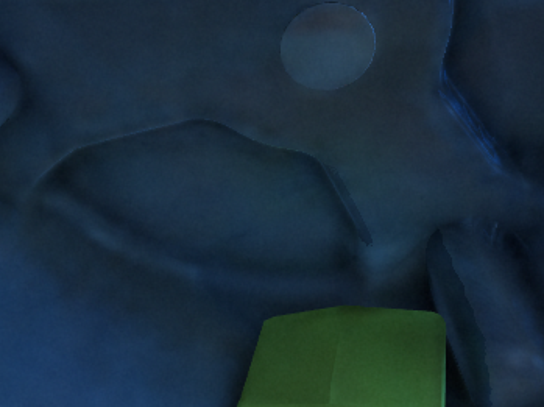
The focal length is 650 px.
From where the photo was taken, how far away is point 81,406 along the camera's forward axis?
0.19 metres

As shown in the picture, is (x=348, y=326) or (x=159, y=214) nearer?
(x=348, y=326)

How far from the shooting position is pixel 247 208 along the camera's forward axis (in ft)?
0.79

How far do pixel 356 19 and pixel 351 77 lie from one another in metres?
0.02

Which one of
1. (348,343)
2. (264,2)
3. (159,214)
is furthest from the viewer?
(159,214)

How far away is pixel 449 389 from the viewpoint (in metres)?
0.21

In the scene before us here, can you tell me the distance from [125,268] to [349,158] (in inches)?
3.61

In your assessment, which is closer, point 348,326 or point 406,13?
point 406,13

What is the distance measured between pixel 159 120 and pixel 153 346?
0.08 meters

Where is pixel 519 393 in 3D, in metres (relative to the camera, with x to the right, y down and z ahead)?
(0.075, 0.058, 0.193)

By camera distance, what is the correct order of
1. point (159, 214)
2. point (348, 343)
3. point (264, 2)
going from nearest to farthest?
point (264, 2), point (348, 343), point (159, 214)

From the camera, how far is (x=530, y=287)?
21.9 cm

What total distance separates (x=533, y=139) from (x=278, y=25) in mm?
104

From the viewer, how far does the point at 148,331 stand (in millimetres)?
225

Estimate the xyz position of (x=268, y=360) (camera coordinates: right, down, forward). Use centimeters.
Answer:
(-0.1, 5.2, 21.3)

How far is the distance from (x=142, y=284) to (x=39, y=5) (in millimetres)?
104

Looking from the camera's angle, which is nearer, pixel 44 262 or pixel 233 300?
pixel 44 262

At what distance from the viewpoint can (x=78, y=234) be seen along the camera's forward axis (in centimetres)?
23.0

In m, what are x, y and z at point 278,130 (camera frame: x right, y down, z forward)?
(0.002, -0.023, 0.204)

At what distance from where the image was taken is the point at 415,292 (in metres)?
0.24

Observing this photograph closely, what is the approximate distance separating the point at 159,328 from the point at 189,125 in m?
0.07

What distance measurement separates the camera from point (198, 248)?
250 millimetres

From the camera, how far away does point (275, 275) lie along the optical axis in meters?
0.26
